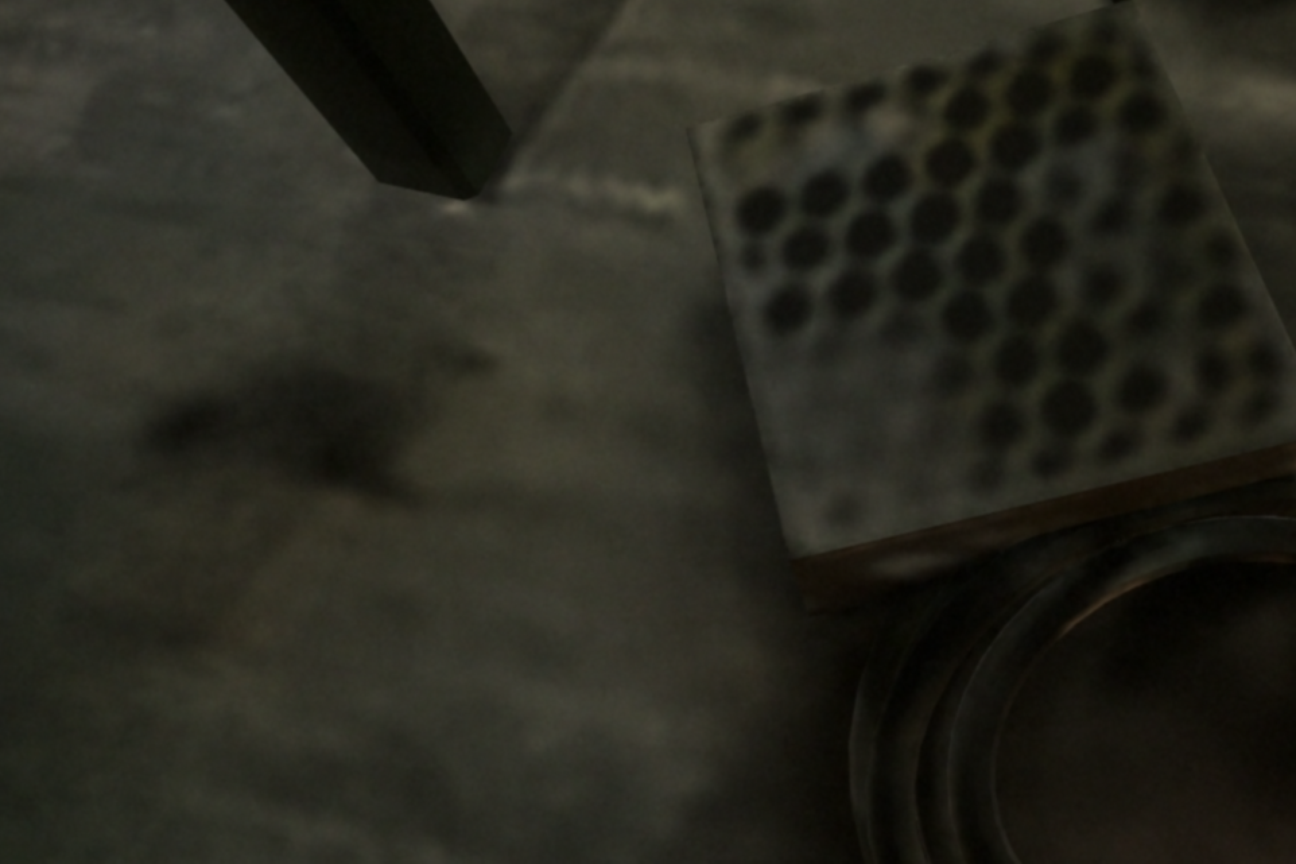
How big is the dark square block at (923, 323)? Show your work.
Actual span ≈ 13.2 cm
Edge pixels: (745, 375), (1239, 231)
Apparent span = √((1239 − 745)² + (375 − 231)²) = 515 px
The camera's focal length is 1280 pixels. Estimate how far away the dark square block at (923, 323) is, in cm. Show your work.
Depth = focal length × actual span / apparent span = 1280 × 13.2 / 515 = 32.8 cm
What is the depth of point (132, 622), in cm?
38.8
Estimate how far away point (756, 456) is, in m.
0.39
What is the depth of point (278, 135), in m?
0.45
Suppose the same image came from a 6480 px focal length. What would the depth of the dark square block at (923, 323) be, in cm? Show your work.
Depth = focal length × actual span / apparent span = 6480 × 13.2 / 515 = 166.1 cm
